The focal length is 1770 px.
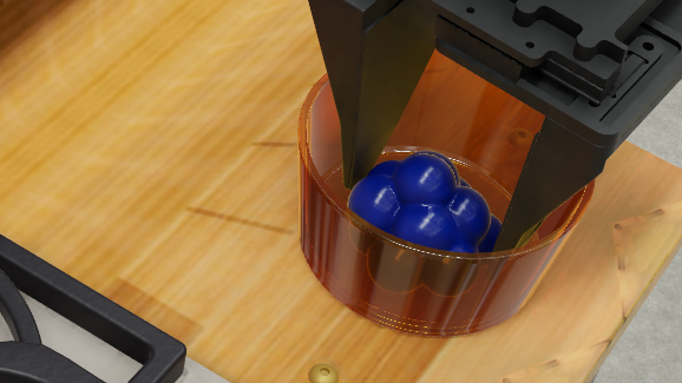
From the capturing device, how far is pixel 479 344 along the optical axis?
55.3 cm

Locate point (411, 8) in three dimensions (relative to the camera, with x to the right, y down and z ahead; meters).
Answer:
(0.021, -0.056, 0.540)

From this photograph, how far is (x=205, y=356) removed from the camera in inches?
20.99

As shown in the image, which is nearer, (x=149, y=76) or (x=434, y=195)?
(x=434, y=195)

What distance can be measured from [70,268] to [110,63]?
9.6cm

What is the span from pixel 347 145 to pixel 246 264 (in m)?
0.050

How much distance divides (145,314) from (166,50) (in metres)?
0.121

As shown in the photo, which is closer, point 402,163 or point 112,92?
point 402,163

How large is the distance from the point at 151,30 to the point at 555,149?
0.620ft

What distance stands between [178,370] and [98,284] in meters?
0.055

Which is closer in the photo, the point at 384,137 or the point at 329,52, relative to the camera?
the point at 329,52

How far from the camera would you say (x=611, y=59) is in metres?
0.487

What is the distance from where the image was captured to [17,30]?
61.9 centimetres

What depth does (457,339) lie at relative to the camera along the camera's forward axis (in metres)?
0.553

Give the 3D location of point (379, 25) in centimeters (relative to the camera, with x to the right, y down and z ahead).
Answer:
(1.1, -4.9, 52.7)

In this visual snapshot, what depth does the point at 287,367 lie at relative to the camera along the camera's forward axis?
0.535 metres

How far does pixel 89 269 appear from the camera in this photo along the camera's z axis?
549mm

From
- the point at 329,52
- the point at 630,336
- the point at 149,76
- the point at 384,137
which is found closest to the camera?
the point at 329,52

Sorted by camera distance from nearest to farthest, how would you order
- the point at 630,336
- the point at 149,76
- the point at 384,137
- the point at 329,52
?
the point at 329,52 < the point at 384,137 < the point at 149,76 < the point at 630,336

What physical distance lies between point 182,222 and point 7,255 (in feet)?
0.231

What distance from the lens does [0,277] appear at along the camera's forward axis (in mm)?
505

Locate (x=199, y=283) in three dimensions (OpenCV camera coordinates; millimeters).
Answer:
(-44, 29, 553)

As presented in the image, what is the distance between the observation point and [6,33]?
0.617 metres
